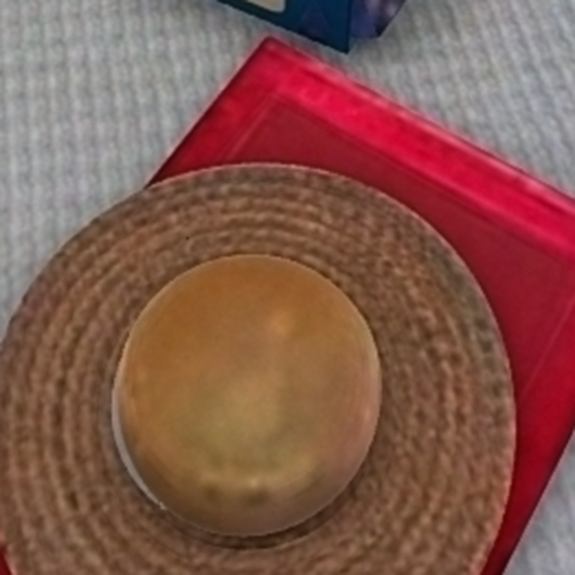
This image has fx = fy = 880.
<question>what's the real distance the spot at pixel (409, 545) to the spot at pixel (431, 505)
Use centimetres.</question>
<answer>1.2 cm</answer>
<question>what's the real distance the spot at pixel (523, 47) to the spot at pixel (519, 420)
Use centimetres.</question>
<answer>14.1 cm</answer>
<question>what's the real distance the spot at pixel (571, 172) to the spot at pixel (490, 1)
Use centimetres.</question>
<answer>7.8 cm</answer>
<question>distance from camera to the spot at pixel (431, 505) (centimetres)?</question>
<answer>25.7 cm</answer>
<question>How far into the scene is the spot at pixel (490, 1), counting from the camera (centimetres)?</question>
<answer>32.9 cm</answer>
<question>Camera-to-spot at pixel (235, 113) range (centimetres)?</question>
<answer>30.5 cm</answer>
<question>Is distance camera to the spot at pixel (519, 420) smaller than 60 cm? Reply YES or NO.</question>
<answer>YES</answer>
